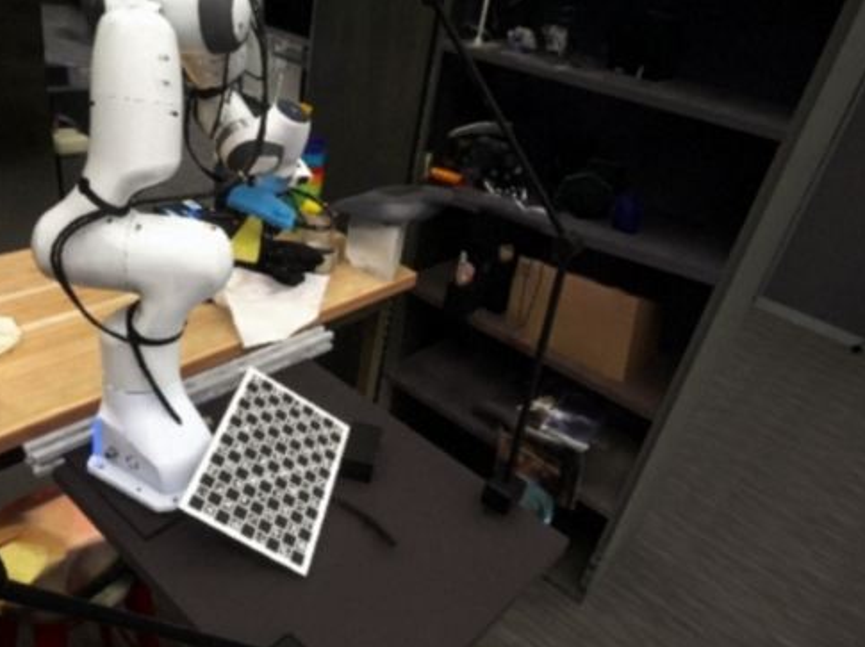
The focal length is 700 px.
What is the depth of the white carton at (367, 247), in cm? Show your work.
Real size ≈ 14.9 cm
Edge pixels: (346, 243), (401, 254)
Size in pixels = sqrt((401 - 346)^2 + (254 - 243)^2) = 56 px
Depth = focal length * real size / size in pixels = 700 * 14.9 / 56 = 186.2 cm
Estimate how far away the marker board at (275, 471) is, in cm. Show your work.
Real size ≈ 19.9 cm
Edge pixels: (212, 438), (327, 498)
Size in pixels = sqrt((327 - 212)^2 + (498 - 438)^2) = 130 px
Depth = focal length * real size / size in pixels = 700 * 19.9 / 130 = 107.2 cm
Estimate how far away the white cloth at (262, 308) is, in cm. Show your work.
Real size ≈ 20.8 cm
Edge pixels: (221, 305), (317, 313)
Size in pixels = sqrt((317 - 221)^2 + (313 - 305)^2) = 96 px
Depth = focal length * real size / size in pixels = 700 * 20.8 / 96 = 151.7 cm
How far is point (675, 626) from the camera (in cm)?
227.9
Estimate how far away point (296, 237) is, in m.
1.933
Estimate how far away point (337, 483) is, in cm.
114.0
